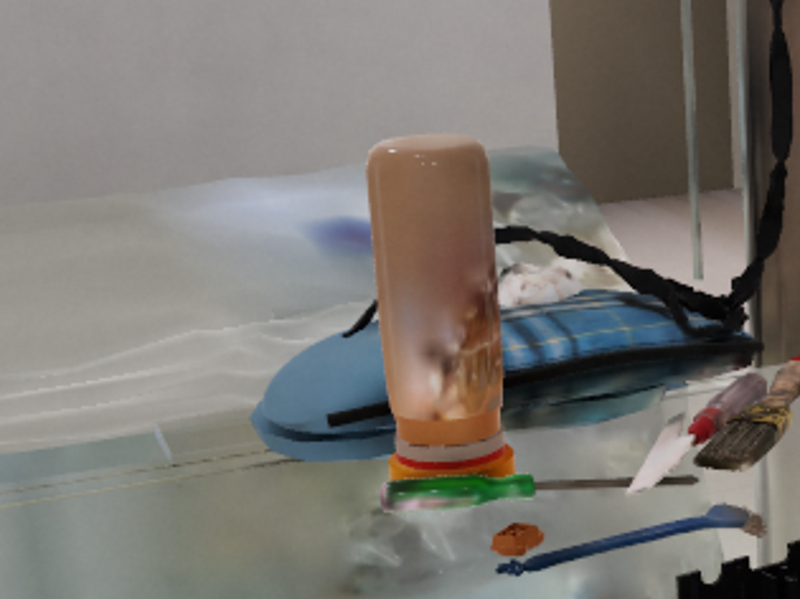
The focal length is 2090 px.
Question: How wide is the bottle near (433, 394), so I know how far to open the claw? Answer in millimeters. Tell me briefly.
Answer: It's about 49 mm across.

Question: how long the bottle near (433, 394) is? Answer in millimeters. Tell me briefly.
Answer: Somewhere around 138 mm.

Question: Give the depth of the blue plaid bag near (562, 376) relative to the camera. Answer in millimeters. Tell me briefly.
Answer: That's 933 mm.

